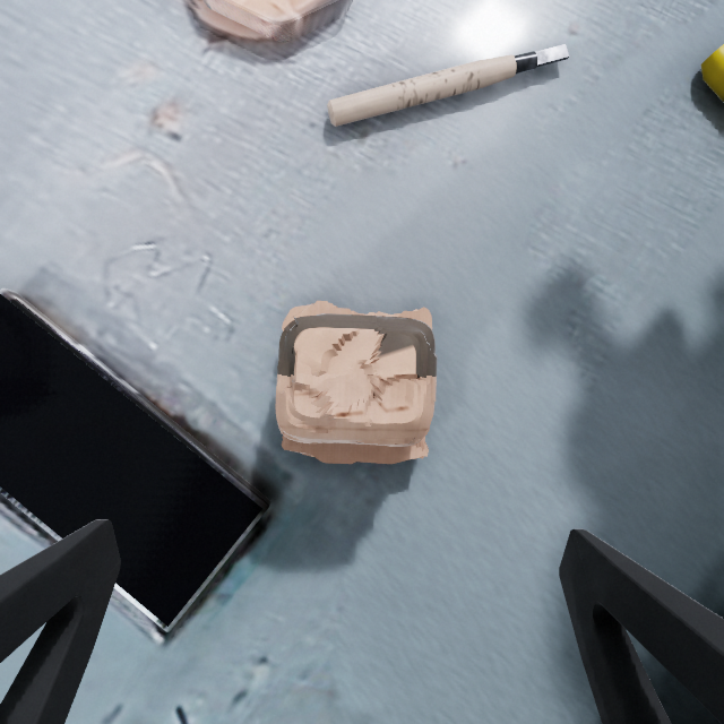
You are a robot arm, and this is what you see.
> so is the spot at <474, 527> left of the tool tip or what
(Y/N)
N
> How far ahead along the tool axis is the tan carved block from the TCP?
approx. 5.7 cm
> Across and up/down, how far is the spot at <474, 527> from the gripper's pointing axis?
6.1 cm to the right; 9.3 cm down
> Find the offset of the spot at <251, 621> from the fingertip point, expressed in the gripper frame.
4.8 cm to the left; 12.9 cm down; 7.7 cm forward
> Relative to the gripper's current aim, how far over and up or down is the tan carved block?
0.7 cm to the right; 0.4 cm up
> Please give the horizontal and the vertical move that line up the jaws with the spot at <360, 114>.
0.6 cm to the right; 9.0 cm up
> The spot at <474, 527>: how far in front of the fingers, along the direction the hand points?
approx. 9.9 cm
